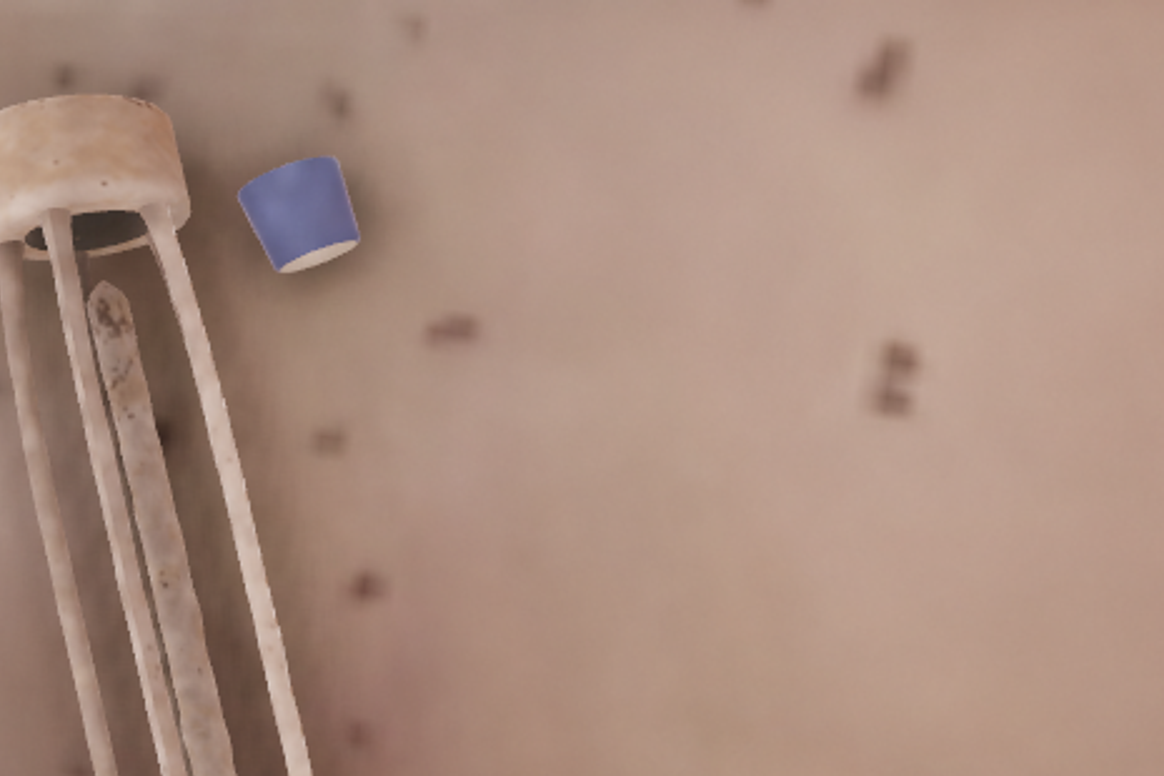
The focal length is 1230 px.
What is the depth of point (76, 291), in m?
0.202
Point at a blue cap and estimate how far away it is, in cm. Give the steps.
Location: (301, 229)
Opposite edges: (283, 165), (316, 264)
Apparent size = √((316 − 283)² + (264 − 165)²) = 104 px
Actual size ≈ 2.0 cm
Distance = focal length × actual size ÷ apparent size = 1230 × 2.0 ÷ 104 = 23.7 cm
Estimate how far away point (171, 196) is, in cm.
21.4
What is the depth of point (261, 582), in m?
0.210
